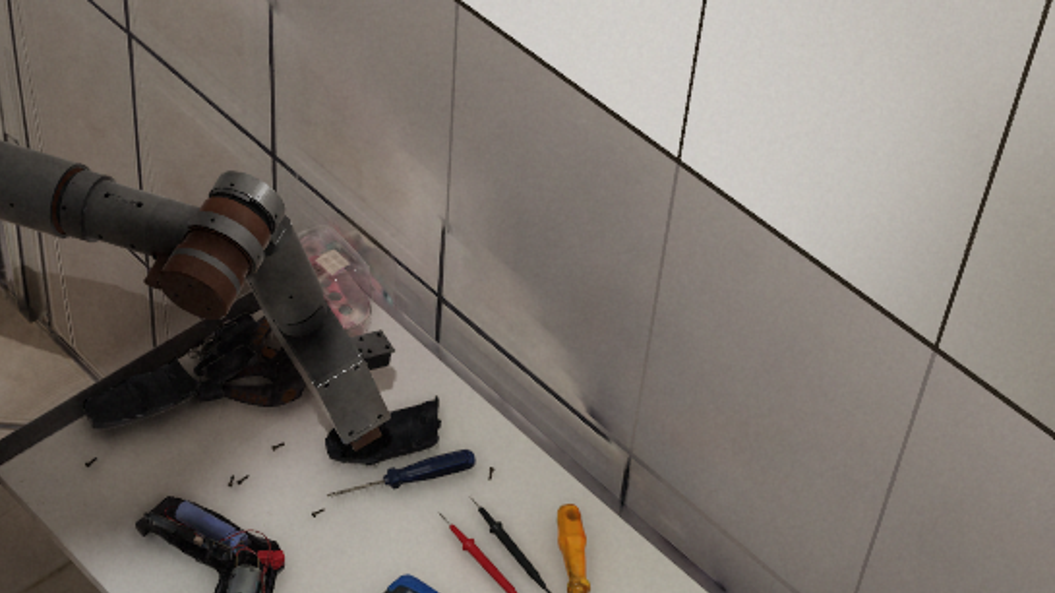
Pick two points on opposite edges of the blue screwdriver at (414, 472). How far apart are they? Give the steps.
True span ≈ 13.3 cm
Edges: (327, 496), (474, 456)
Apparent span = √((474 - 327)² + (496 - 456)²) = 152 px
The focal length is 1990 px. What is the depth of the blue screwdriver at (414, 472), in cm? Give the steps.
Depth = focal length × true span / apparent span = 1990 × 13.3 / 152 = 174.1 cm
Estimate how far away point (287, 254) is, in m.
1.50
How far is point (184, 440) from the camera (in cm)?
177.0
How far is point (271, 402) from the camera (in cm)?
179.5
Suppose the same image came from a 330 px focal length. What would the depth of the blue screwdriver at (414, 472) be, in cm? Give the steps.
Depth = focal length × true span / apparent span = 330 × 13.3 / 152 = 28.9 cm
